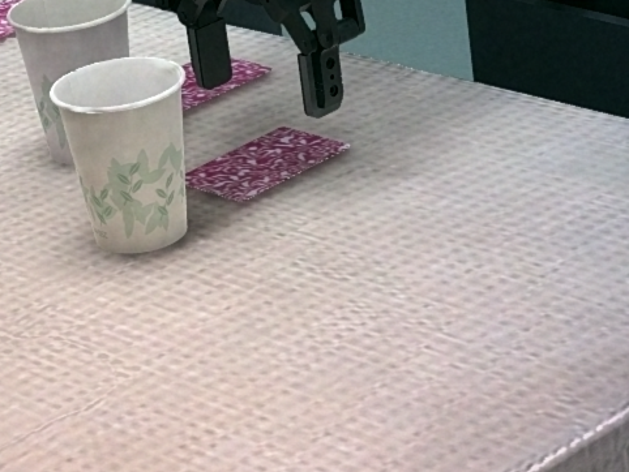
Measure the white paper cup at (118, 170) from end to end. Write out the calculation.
Physical span ≈ 10.6 cm
Edges: (117, 58), (119, 252)
Apparent span = sqrt((119 - 117)^2 + (252 - 58)^2) = 194 px
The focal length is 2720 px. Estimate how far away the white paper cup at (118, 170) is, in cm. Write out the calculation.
Distance = focal length * physical span / apparent span = 2720 * 10.6 / 194 = 148.6 cm
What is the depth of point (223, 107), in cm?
162.1
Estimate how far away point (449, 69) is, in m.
3.444
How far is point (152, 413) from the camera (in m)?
1.278
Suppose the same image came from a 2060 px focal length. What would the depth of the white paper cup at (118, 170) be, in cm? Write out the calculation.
Distance = focal length * physical span / apparent span = 2060 * 10.6 / 194 = 112.6 cm
